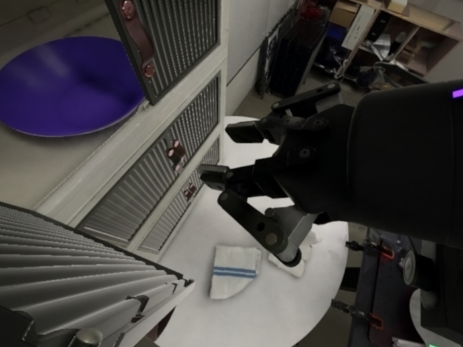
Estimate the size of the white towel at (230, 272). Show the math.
Physical size ≈ 14.8 cm
Endpoints: (213, 270), (256, 276)
Size in the image = sqrt((256 - 213)^2 + (276 - 270)^2) = 43 px
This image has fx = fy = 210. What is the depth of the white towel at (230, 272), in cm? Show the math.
Distance = focal length * physical size / size in the image = 210 * 14.8 / 43 = 72.3 cm
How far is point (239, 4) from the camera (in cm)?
105.8
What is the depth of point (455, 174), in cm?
7.0
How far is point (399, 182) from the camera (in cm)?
8.0
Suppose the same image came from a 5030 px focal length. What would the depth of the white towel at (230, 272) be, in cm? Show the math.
Distance = focal length * physical size / size in the image = 5030 * 14.8 / 43 = 1731.3 cm
